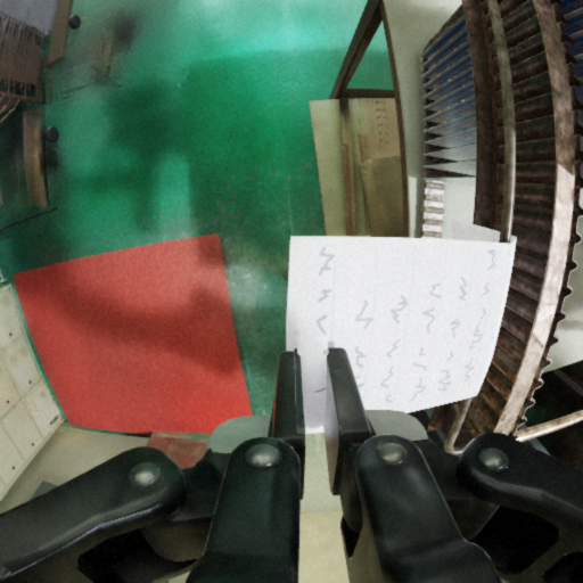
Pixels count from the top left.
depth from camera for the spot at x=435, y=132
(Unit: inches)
Approximately 10.9 in.
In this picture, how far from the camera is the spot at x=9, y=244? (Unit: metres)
Depth: 1.120 m.
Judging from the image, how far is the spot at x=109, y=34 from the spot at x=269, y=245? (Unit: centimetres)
Straight line: 126.8 cm.
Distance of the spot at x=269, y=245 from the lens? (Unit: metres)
That's 1.140 m.
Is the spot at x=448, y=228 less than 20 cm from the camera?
Nope
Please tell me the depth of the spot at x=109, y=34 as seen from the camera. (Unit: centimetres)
I'd say 83.0 cm.
